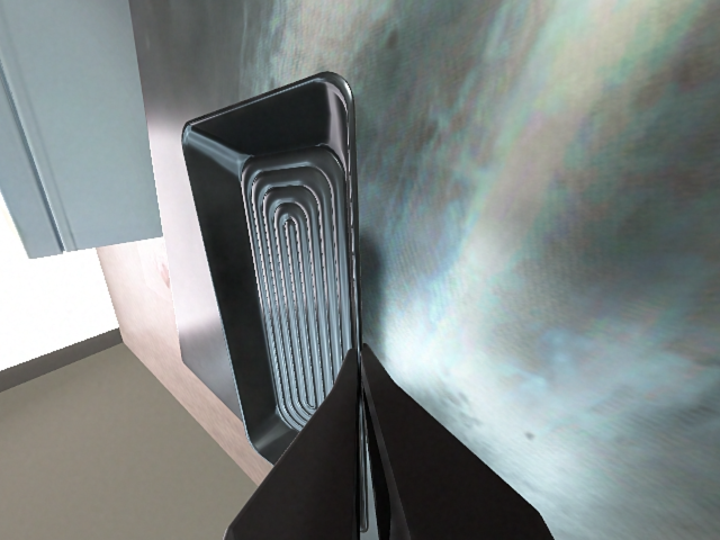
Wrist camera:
Relative to the camera, the point at (x=327, y=415) sits at a depth of six centimetres.
Seen from the camera, the point at (x=216, y=251) lies at a depth of fourteen centimetres.
The range from the camera to the point at (x=222, y=198) is thirteen centimetres.
In this image, the depth of the point at (x=33, y=153) is roughly fifty-four centimetres.
The point at (x=129, y=38) has a depth from the camera of sixty-one centimetres.
Taking depth into account, the point at (x=327, y=415) and the point at (x=222, y=198) are twelve centimetres apart.
The depth of the point at (x=351, y=398) is seven centimetres.
Between the point at (x=351, y=398) and the point at (x=33, y=153), the distance is ninety-four centimetres.
